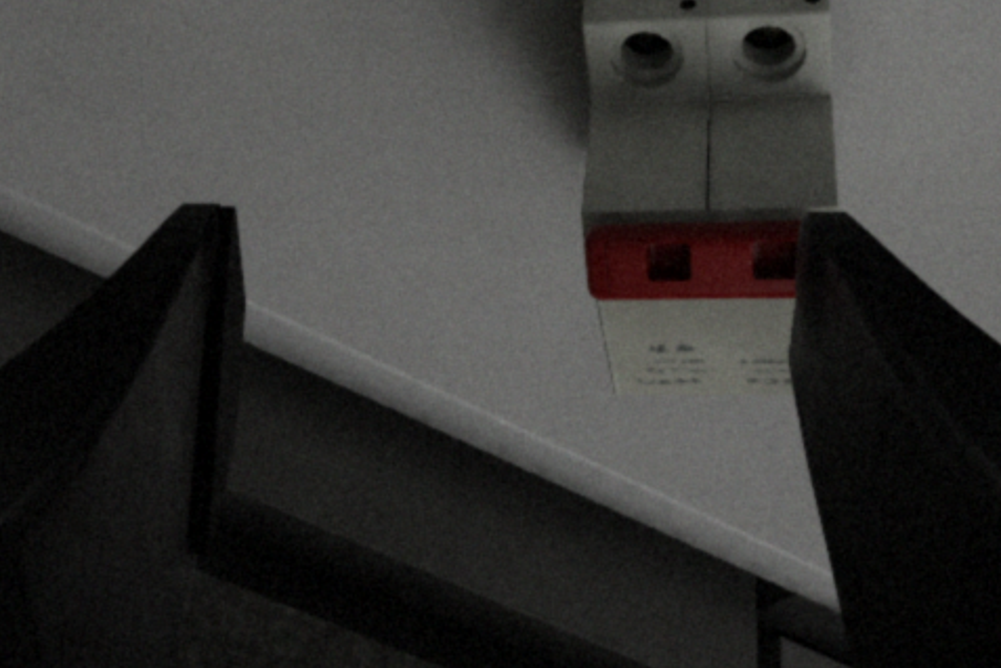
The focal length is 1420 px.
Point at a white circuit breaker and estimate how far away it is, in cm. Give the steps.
Location: (693, 59)
Edges: (589, 119), (832, 119)
Size in pixels = 832 − 589 = 243 px
Physical size ≈ 3.3 cm
Depth = focal length × physical size / size in pixels = 1420 × 3.3 / 243 = 19.3 cm
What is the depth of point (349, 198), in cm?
29.1
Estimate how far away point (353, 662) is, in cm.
29.3
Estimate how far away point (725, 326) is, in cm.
20.1
